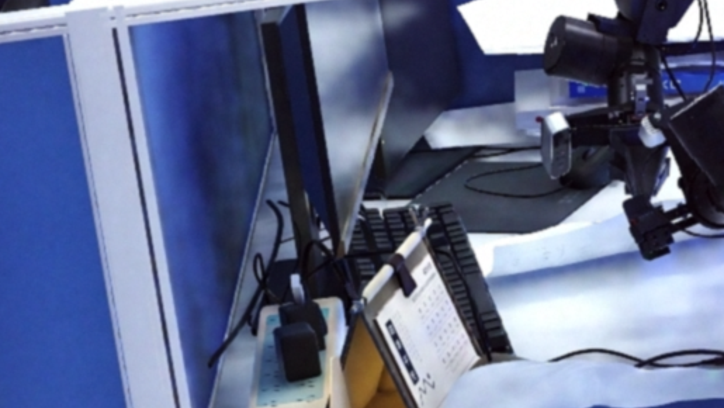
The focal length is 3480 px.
[request] Which lies at the greater depth: the spot at <266, 86> or the spot at <584, 311>?
[reply] The spot at <266, 86>.
[request] Guess how far the spot at <700, 215> is from the lens.
[reply] 326 centimeters.
[request] How far are the white paper located at <505, 251> and the spot at <419, 245> from each other?
[reply] 28 centimeters.
[request] What is the Euclidean distance between the spot at <700, 215> and the spot at <184, 100>?
[reply] 51 centimeters.
[request] camera to the white paper located at <505, 251> distance pls
[reply] 341 centimeters.
[request] So how far away from us is the spot at <720, 180> in this picture?
[reply] 318 centimeters.
[request] Can you tell how far the spot at <647, 2> is from the camera?
[reply] 350 centimeters.
[request] What's the 3D distance the spot at <720, 180> to the spot at <584, 311>?
[reply] 25 centimeters.
